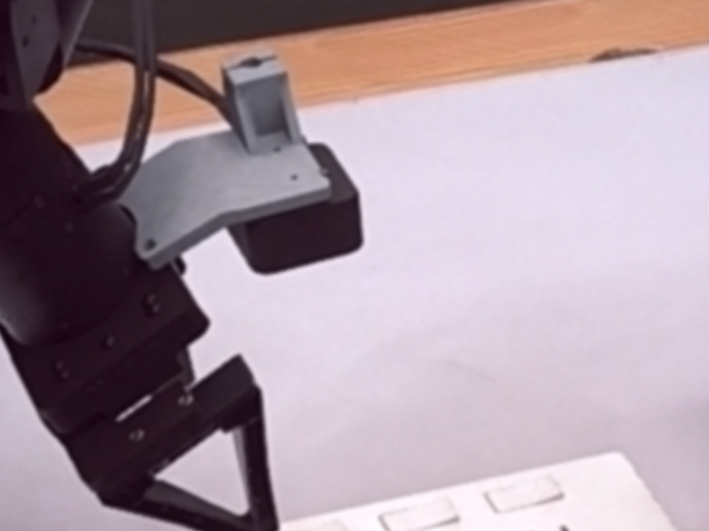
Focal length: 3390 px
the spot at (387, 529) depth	131 cm
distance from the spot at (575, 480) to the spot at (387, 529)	8 cm
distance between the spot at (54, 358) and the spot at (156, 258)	5 cm
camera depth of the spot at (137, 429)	115 cm
